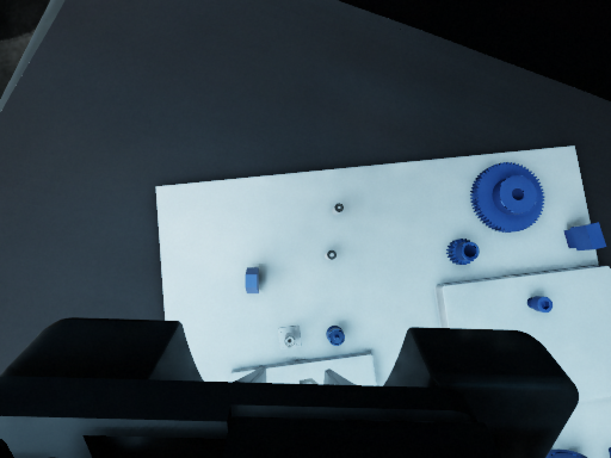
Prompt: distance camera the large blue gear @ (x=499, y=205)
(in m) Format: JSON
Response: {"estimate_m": 0.298}

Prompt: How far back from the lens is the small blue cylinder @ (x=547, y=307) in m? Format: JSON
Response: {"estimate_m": 0.278}

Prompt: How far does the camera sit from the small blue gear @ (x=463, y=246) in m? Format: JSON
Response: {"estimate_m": 0.286}

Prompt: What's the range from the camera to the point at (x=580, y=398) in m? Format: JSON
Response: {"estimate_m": 0.284}

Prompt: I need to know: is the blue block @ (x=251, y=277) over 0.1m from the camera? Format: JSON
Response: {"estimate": true}

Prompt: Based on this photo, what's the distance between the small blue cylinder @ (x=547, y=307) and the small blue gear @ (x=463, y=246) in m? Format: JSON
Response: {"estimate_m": 0.080}

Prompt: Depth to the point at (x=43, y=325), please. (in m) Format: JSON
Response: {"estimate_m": 0.288}

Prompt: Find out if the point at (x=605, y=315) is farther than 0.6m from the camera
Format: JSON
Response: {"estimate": false}

